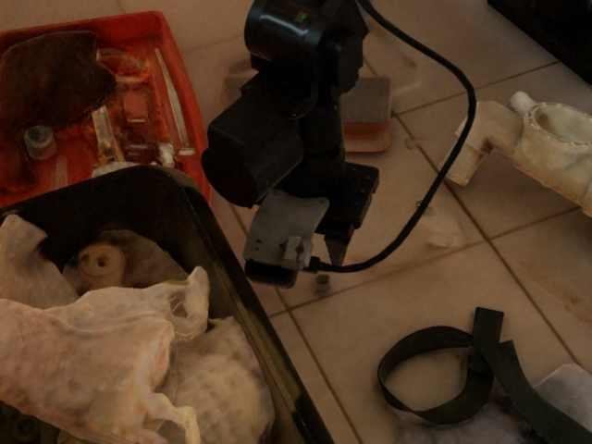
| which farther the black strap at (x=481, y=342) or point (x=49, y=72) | Point (x=49, y=72) |
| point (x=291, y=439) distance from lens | 34.5 inches |
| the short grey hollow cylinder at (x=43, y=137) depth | 53.6 inches |
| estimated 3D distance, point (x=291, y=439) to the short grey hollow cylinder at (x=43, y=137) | 23.6 inches |
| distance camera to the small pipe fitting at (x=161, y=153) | 51.1 inches |
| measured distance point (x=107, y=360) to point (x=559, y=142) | 20.2 inches |
